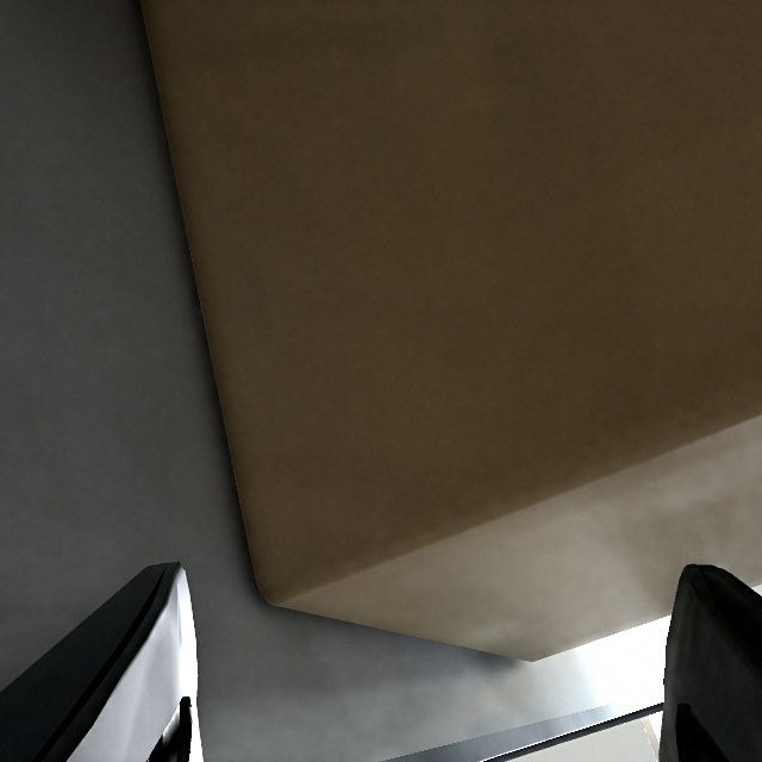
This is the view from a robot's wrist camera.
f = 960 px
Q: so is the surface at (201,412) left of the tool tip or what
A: yes
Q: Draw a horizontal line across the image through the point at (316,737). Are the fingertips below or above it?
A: above
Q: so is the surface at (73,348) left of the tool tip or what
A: yes
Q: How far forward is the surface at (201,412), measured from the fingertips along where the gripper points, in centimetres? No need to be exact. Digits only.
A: 7
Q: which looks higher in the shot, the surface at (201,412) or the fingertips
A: the surface at (201,412)
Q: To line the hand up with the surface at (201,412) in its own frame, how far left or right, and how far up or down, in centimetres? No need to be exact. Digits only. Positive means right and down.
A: [-3, 2]
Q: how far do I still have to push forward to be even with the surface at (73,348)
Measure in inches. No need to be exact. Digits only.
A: 2
